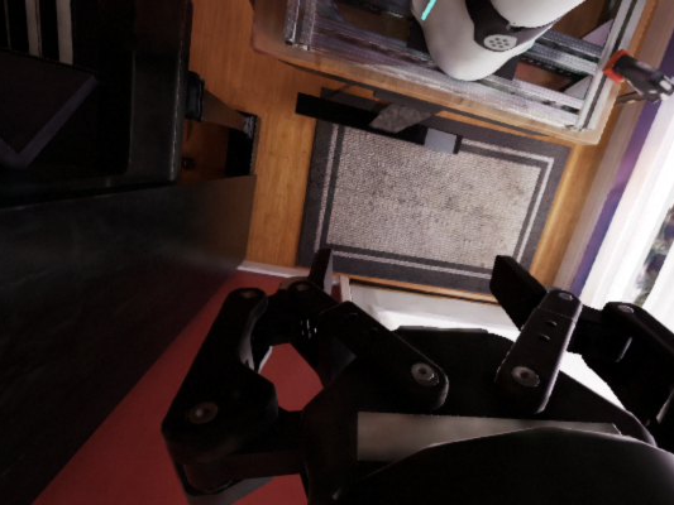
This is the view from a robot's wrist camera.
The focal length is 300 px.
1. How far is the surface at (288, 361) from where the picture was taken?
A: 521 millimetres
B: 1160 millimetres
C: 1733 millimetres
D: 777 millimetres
D
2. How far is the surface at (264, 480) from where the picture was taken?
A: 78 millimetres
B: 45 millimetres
A
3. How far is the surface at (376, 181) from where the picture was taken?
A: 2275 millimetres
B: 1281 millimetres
B
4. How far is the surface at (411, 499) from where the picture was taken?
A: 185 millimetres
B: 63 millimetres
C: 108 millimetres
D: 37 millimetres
D
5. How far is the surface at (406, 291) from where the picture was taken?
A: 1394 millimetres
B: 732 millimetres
A
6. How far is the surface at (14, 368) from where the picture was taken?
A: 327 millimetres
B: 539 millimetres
A
